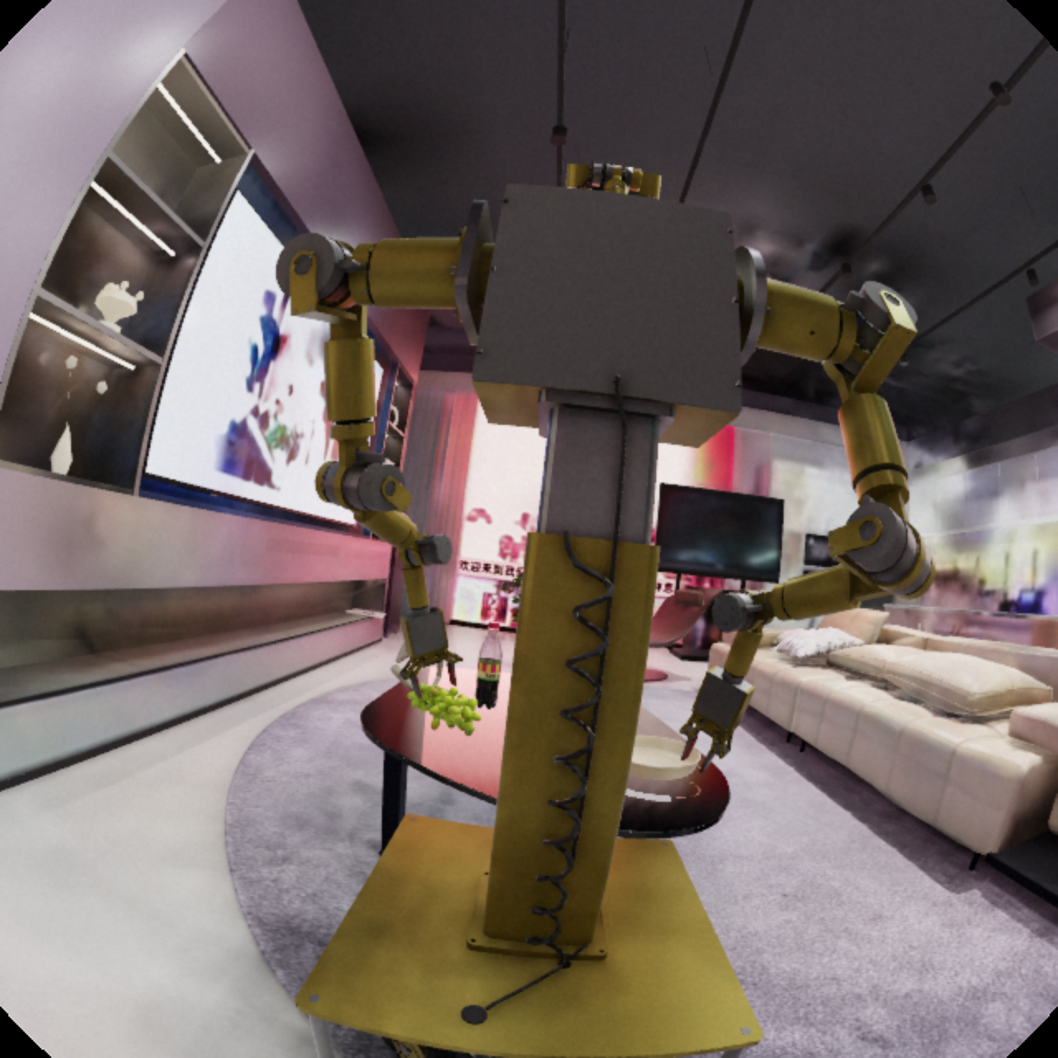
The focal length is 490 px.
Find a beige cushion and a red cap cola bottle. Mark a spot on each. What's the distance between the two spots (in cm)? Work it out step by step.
Beige cushion: at (969, 678), depth ~ 118.9 cm
Red cap cola bottle: at (493, 653), depth ~ 125.2 cm
Gap across the image ~ 167.0 cm
Depth gap = 125.2 - 118.9 = 6.3 cm
Total distance = sqrt(gap across the image**2 + depth gap**2) = sqrt(167.0**2 + 6.3**2) = 167.1 cm
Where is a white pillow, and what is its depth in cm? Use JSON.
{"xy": [810, 648], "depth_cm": 240.1}
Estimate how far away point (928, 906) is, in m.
0.67
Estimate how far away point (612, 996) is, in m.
0.37
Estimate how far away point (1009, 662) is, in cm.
137.9
